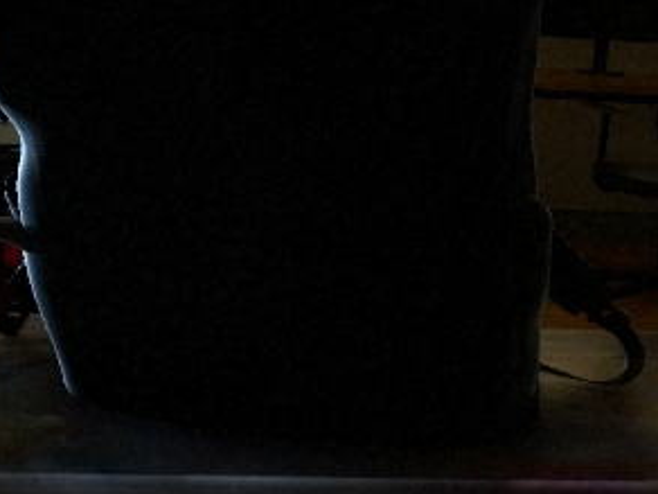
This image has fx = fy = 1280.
**In this photo, does pixel (239, 75) lie less than 30 cm from the point the shot was taken from? True or false?**
False

**Quick check: how far is the black backpack near (273, 12) from pixel (411, 215)?**
14.3 cm

**Find the distance between the black backpack near (273, 12) and the camera.**
73.4 cm

**What depth would a depth sensor at the camera report for pixel (70, 89)?**
79.0 cm

**How far into the scene is pixel (402, 443), counting from the camera?**
81.4 cm

**From this vantage point, how far off is pixel (415, 249)?**
76.6 cm

**depth of pixel (530, 267)**
79.6 cm

**Could you estimate how far pixel (95, 391) is from the camera?**
85.4 cm

